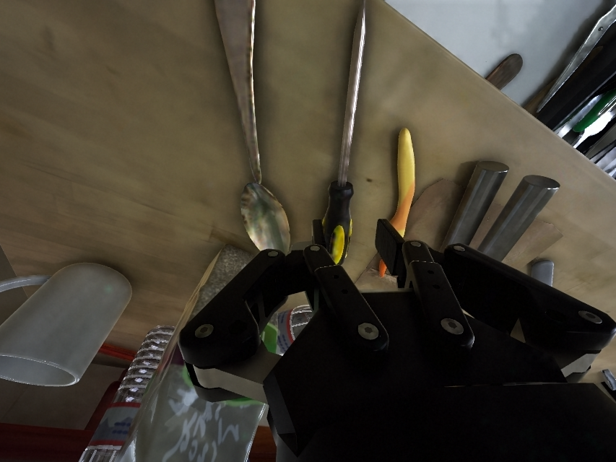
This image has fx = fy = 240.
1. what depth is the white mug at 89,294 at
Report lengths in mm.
246 mm.
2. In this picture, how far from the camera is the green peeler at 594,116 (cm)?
30.2 cm.
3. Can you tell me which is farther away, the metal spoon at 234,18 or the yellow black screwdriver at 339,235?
The yellow black screwdriver.
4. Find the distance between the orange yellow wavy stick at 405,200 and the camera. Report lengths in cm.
20.4 cm.
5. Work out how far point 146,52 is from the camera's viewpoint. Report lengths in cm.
14.9 cm.
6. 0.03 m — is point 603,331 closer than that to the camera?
No.
